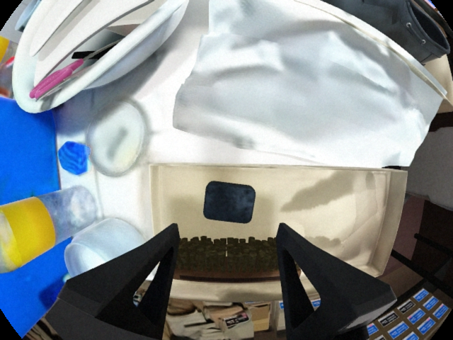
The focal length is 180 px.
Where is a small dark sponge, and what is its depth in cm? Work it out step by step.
Location: (223, 196)
Edge pixels: (204, 199), (254, 205)
Apparent span = sqrt((254 - 204)**2 + (205 - 199)**2) = 50 px
Physical span ~ 4.8 cm
Depth = focal length * physical span / apparent span = 180 * 4.8 / 50 = 17.3 cm
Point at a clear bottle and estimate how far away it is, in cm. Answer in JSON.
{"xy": [76, 205], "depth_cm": 16.3}
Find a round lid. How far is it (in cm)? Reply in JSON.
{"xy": [112, 135], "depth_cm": 19.4}
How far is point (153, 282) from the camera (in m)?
0.082
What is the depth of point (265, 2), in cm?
8.5
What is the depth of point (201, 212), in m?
0.200
